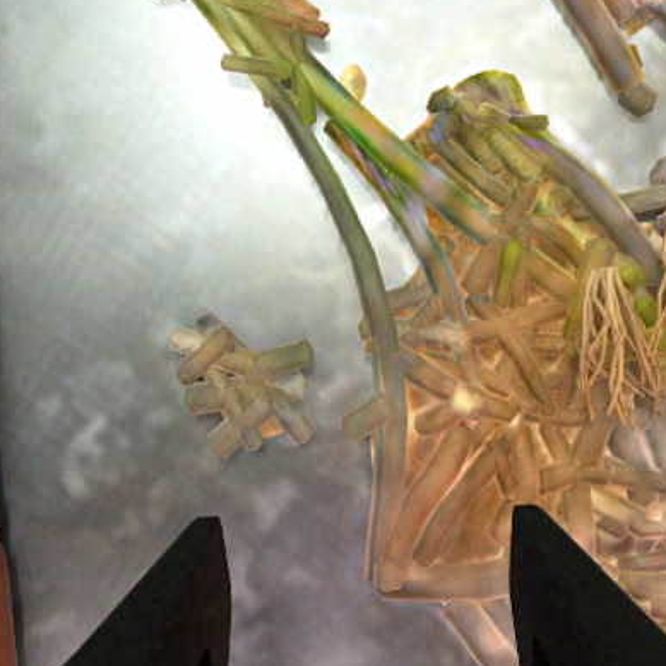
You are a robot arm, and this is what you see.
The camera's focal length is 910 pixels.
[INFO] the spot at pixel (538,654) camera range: 10 cm
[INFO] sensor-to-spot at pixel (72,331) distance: 17 cm
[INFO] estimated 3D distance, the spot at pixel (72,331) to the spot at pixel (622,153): 11 cm
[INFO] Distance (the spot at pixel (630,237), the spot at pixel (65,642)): 12 cm
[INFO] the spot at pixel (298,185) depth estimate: 17 cm
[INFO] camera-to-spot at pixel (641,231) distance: 16 cm
